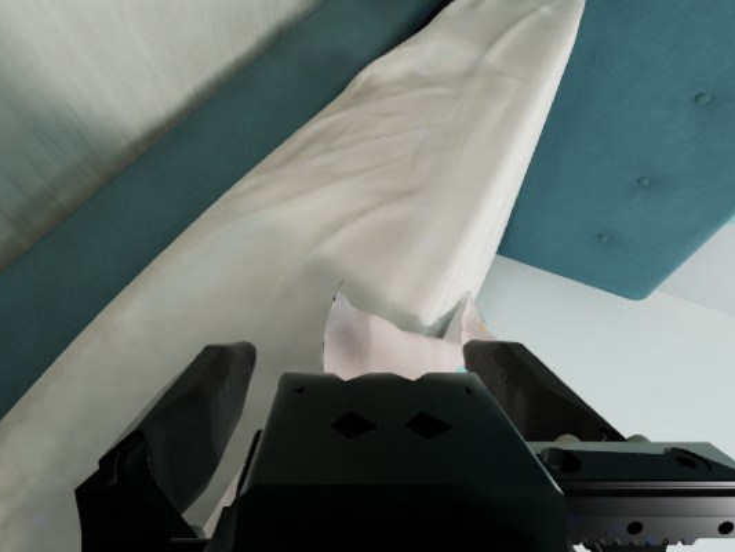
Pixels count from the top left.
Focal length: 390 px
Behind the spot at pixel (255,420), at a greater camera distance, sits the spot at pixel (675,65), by 21 in.
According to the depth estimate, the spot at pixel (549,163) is 43 in from the camera.
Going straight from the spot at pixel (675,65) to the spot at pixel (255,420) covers 40 in.
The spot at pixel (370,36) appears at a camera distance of 26 in.
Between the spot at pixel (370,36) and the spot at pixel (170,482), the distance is 28 in.
